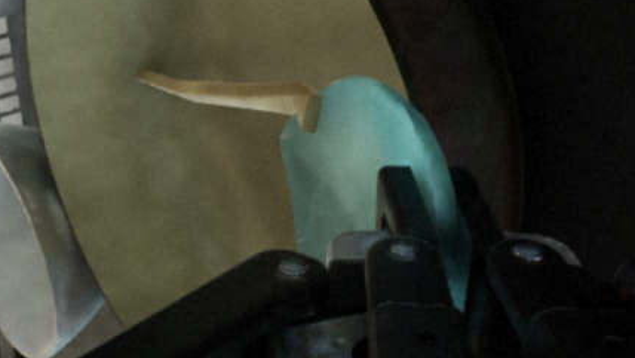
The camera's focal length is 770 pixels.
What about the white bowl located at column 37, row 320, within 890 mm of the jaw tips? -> yes
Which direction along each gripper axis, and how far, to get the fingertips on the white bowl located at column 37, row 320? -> left 200 mm, then down 226 mm, then forward 286 mm
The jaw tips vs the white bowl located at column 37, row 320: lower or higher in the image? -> higher
